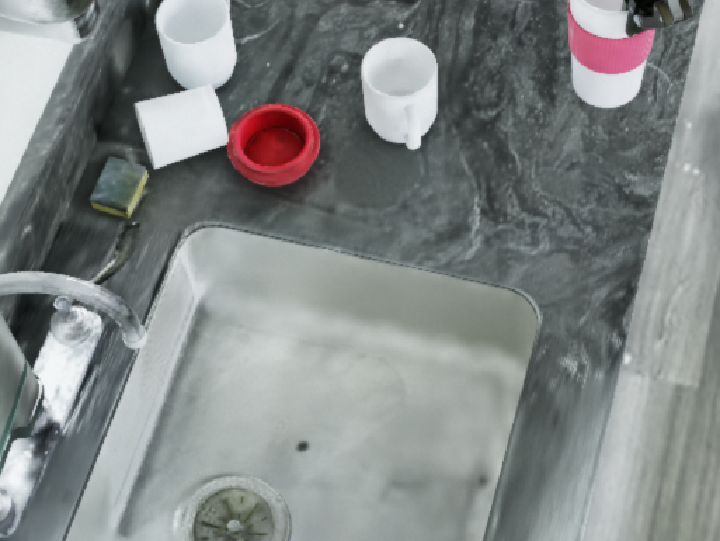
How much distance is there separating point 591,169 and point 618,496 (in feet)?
2.843

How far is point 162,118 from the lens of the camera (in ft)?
5.364

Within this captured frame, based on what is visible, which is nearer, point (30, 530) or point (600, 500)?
point (30, 530)

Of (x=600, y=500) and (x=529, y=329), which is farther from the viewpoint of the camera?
(x=600, y=500)

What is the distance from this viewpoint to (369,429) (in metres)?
1.686

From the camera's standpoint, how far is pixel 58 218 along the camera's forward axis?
5.409ft

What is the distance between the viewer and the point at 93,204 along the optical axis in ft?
5.444

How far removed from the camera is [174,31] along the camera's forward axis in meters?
1.724

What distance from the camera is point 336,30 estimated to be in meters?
1.767

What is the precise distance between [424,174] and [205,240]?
0.794 feet

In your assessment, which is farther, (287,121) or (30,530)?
(287,121)

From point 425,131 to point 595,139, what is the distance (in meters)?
0.181

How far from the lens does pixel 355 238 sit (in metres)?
1.632

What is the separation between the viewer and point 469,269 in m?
1.607

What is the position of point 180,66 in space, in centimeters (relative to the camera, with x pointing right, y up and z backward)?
(-19.3, 21.8, -169.1)

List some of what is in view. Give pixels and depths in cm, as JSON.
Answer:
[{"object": "white cup", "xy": [178, 122], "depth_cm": 163.7}, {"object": "white mug", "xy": [400, 117], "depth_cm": 163.5}, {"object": "tap handle", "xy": [132, 232], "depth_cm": 153.2}, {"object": "small red bowl", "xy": [260, 155], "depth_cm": 167.8}, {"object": "faucet", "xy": [131, 325], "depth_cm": 133.1}]

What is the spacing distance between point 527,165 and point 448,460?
0.322m

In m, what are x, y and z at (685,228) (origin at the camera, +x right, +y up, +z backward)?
(0.539, 0.070, -2.610)
